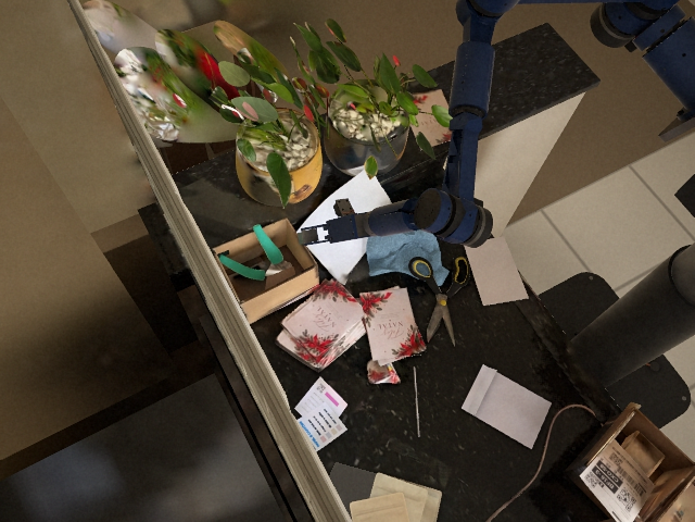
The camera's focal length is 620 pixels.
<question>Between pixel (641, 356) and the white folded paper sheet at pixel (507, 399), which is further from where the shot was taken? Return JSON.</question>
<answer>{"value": "pixel (641, 356)"}</answer>
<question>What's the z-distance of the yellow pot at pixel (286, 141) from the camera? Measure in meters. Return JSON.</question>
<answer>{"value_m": 1.20}</answer>
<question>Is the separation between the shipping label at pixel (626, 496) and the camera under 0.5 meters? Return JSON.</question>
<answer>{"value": false}</answer>
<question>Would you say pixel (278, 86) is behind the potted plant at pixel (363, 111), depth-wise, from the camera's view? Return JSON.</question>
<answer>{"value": false}</answer>
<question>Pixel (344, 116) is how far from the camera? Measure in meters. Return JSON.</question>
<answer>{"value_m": 1.24}</answer>
